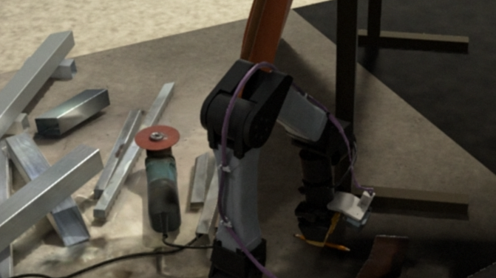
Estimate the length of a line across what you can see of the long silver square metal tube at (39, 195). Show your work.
Real size ≈ 6.7 cm
Endpoints: (29, 182), (51, 210)
Size in pixels = √((51 − 29)² + (210 − 182)²) = 36 px
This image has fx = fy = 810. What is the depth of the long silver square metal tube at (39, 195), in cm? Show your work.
Depth = focal length × real size / size in pixels = 810 × 6.7 / 36 = 150.8 cm
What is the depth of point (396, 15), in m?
2.400
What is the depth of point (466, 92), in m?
2.063
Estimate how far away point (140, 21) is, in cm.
234.4
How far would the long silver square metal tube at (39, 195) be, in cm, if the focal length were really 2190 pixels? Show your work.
Depth = focal length × real size / size in pixels = 2190 × 6.7 / 36 = 407.6 cm
